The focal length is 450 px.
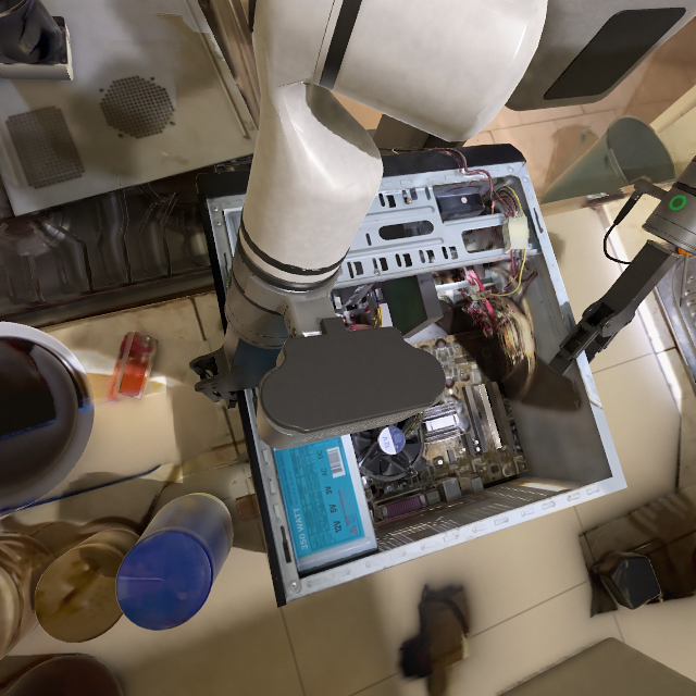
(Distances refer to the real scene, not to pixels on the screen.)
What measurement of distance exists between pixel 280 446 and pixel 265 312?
0.250 ft

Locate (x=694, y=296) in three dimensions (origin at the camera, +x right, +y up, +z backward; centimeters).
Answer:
(58.4, 8.7, -76.3)

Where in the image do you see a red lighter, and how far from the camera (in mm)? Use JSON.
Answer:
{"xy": [137, 377], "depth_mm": 535}

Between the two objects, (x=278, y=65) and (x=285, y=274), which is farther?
(x=285, y=274)

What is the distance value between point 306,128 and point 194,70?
2.118 feet

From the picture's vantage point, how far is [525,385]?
578 millimetres

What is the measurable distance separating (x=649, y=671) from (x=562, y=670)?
0.316 feet

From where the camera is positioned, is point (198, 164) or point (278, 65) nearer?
point (278, 65)

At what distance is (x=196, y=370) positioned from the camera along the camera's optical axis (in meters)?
0.356

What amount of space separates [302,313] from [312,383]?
1.65 inches

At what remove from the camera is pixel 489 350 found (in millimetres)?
631

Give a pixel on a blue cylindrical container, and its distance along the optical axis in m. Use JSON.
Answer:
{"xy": [203, 519], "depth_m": 0.402}

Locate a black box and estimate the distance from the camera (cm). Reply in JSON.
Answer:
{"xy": [634, 584], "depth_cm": 60.3}

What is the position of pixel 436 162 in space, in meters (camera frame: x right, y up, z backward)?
(0.095, 0.198, -0.483)

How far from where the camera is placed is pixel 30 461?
1.645ft

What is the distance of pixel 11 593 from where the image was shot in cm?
39.7

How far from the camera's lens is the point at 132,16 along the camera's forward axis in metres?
0.675

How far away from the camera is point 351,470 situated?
411 millimetres

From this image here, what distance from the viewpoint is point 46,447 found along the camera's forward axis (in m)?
0.507

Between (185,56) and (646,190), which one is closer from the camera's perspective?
(646,190)
